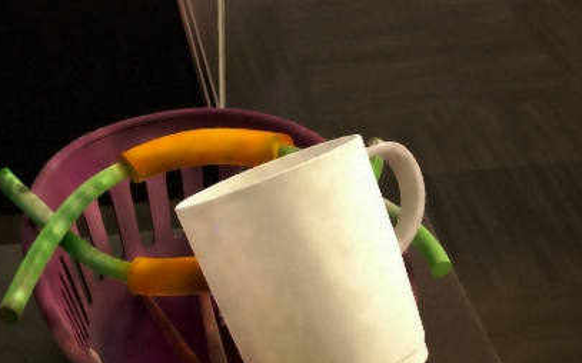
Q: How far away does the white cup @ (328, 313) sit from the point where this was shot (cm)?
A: 33.7
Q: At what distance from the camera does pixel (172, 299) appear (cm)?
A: 54.4
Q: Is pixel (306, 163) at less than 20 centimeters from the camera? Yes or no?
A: no
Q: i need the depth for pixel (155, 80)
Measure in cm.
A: 193.8
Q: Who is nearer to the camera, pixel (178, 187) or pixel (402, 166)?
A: pixel (402, 166)
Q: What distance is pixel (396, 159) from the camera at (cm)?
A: 39.7
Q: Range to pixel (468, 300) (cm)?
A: 55.8
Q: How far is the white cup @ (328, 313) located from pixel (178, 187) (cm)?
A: 132.3
